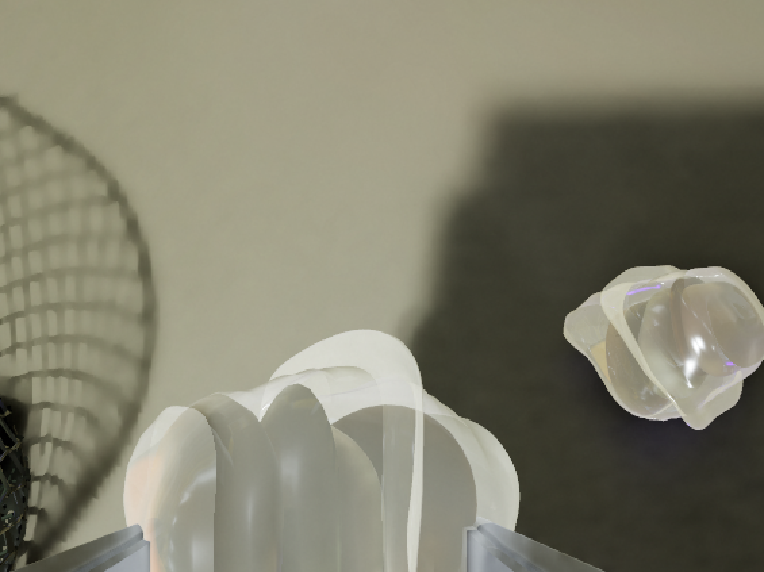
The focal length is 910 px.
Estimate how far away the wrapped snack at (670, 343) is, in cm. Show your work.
True size ≈ 4.0 cm
Edge pixels: (610, 392), (745, 284)
Apparent size = √((745 - 610)² + (392 - 284)²) = 173 px
Distance from the camera = focal length × true size / apparent size = 910 × 4.0 / 173 = 21.0 cm
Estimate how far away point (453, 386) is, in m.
0.24
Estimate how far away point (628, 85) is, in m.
0.26
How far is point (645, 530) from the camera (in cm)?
22.1
